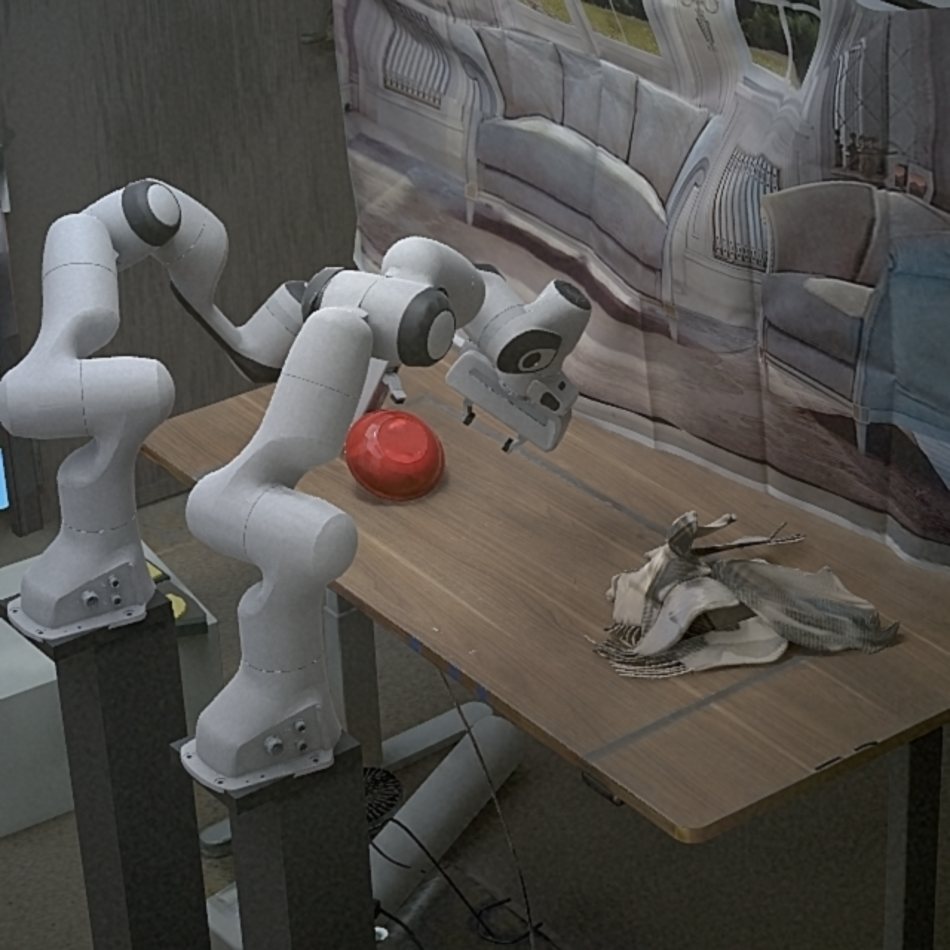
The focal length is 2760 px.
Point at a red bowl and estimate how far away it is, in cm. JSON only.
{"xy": [389, 437], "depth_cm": 440.1}
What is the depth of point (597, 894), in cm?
491.5
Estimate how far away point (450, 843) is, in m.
5.00
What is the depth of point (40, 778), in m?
5.14
